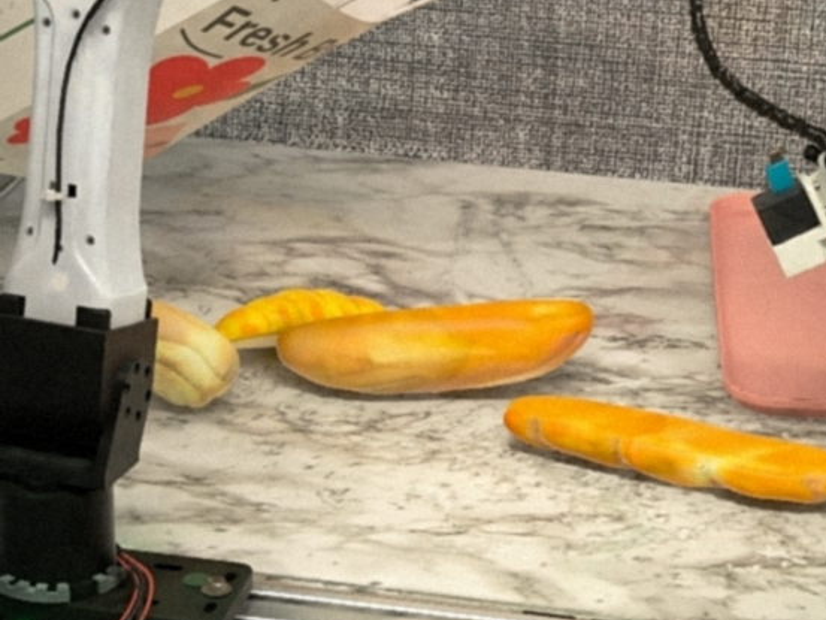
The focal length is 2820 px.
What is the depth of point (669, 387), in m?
1.784
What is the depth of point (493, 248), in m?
2.004
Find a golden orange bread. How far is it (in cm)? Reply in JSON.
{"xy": [456, 332], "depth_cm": 172.3}
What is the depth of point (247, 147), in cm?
219.5
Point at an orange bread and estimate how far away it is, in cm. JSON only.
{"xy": [780, 469], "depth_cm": 161.0}
